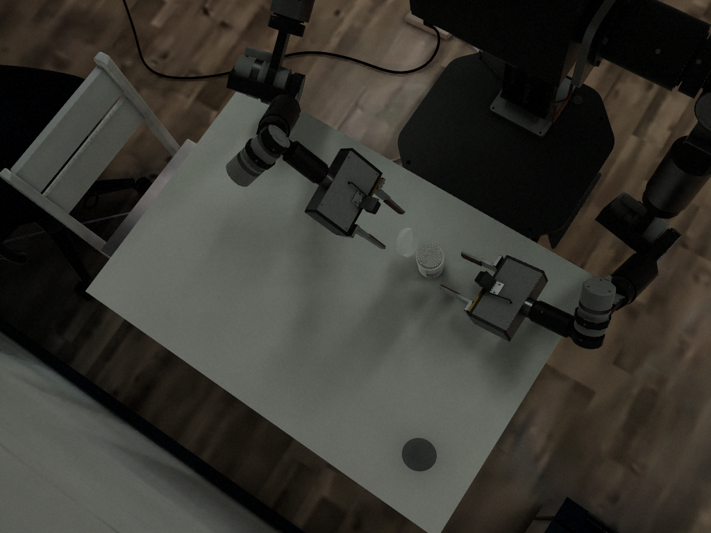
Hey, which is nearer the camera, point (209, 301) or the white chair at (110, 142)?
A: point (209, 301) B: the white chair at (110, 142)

A

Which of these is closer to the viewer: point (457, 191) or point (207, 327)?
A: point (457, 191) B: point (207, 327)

B

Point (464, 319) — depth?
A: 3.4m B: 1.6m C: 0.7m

B

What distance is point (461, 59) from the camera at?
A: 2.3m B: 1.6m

A

